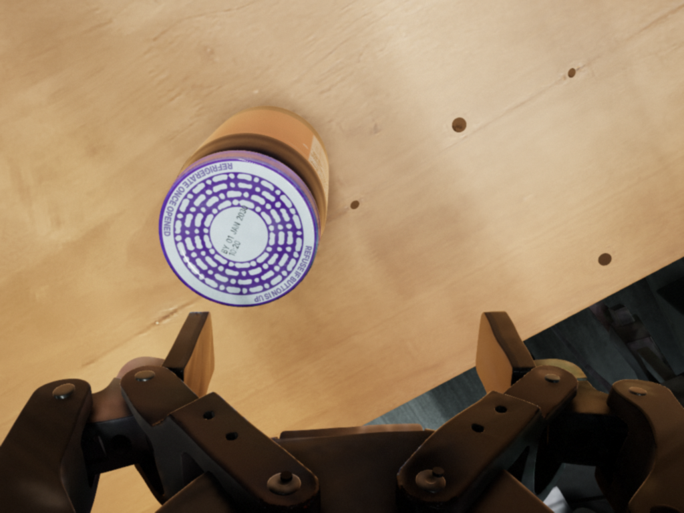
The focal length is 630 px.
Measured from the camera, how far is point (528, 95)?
36.5cm

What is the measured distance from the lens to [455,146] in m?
0.38

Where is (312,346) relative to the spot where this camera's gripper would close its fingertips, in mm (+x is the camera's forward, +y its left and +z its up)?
(211, 23, -40)

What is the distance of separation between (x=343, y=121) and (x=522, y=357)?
0.23 metres

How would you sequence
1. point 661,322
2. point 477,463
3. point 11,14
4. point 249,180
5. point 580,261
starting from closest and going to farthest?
1. point 477,463
2. point 249,180
3. point 11,14
4. point 580,261
5. point 661,322

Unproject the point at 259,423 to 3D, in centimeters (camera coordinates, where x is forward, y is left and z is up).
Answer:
(44.7, 5.9, -12.0)

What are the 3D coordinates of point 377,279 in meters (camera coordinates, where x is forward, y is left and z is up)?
(0.407, -0.023, -0.015)

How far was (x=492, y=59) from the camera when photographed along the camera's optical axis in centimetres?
35.8

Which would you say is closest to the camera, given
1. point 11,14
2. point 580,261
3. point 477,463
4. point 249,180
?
point 477,463

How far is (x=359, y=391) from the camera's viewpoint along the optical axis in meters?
0.44

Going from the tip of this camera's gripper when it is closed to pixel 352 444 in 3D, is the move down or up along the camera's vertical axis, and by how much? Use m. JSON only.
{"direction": "down", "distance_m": 0.018}

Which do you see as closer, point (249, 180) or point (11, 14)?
point (249, 180)

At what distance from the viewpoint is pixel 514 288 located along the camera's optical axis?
41.0 centimetres

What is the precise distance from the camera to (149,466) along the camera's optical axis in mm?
156

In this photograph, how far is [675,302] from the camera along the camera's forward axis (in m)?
1.18

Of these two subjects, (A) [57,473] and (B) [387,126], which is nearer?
(A) [57,473]

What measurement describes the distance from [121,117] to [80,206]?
2.49 inches

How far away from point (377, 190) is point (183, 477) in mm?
270

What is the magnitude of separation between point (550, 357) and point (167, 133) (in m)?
1.23

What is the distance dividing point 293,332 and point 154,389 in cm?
27.1

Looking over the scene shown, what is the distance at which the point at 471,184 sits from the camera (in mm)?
384

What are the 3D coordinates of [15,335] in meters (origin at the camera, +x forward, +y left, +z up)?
(0.420, 0.219, -0.053)

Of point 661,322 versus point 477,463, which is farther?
point 661,322

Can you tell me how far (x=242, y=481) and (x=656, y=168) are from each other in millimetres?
353

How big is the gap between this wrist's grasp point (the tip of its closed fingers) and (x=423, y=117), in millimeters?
193

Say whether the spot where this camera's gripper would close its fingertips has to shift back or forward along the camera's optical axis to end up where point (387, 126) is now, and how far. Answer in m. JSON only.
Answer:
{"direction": "forward", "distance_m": 0.158}

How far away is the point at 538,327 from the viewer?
1.380ft
